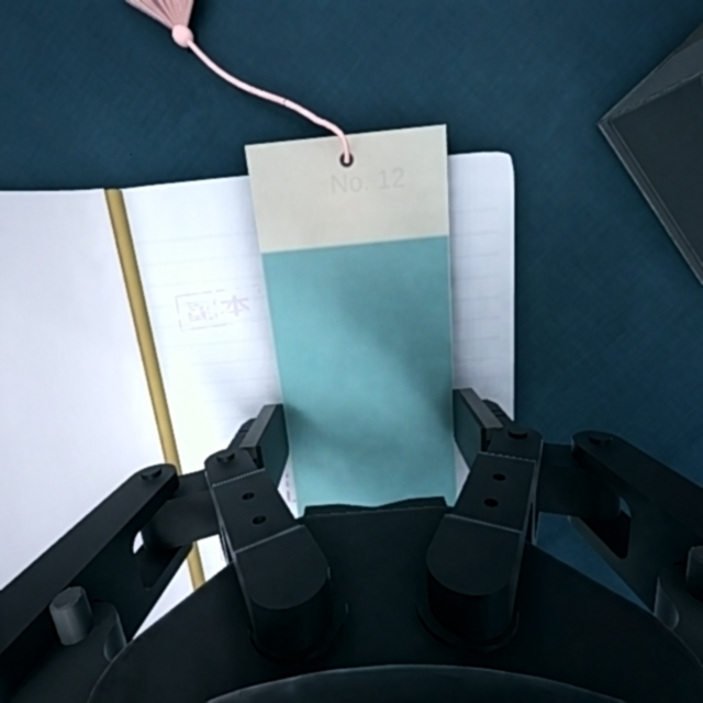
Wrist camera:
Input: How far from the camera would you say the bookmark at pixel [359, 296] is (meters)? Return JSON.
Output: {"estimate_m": 0.142}
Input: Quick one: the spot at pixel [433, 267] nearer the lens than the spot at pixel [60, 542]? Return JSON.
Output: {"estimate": false}
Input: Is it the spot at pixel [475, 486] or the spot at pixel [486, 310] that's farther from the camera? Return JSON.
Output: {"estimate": "spot at pixel [486, 310]"}
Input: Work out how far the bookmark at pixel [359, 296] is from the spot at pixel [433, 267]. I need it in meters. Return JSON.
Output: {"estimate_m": 0.028}
